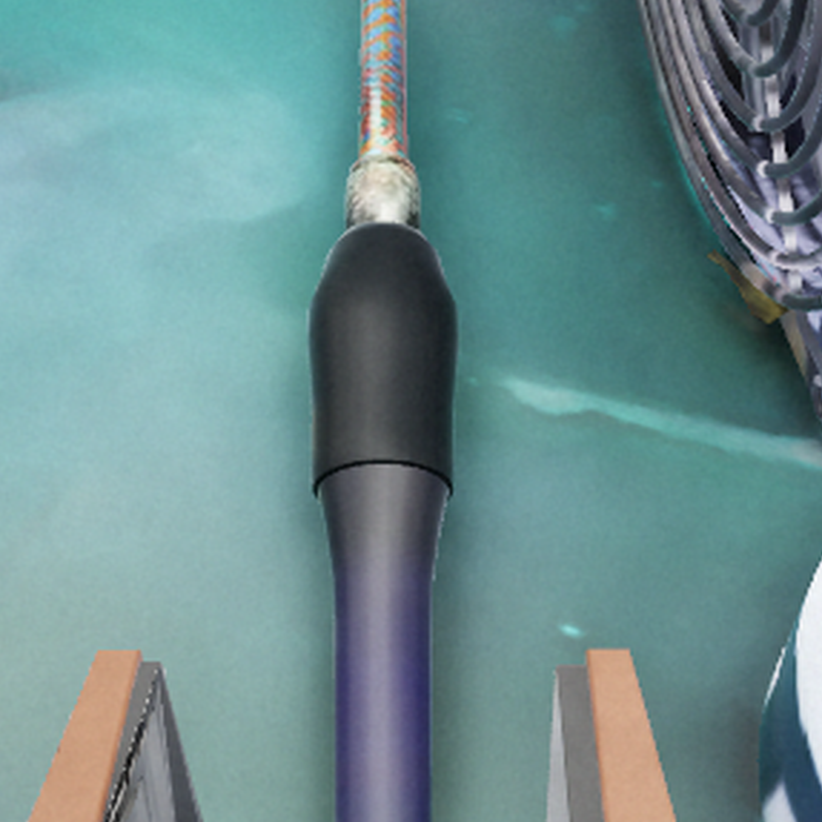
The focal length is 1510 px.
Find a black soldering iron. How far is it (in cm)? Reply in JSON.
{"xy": [405, 353], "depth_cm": 22.6}
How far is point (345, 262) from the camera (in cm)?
23.3
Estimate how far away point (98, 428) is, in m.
0.247
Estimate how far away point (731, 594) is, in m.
0.235
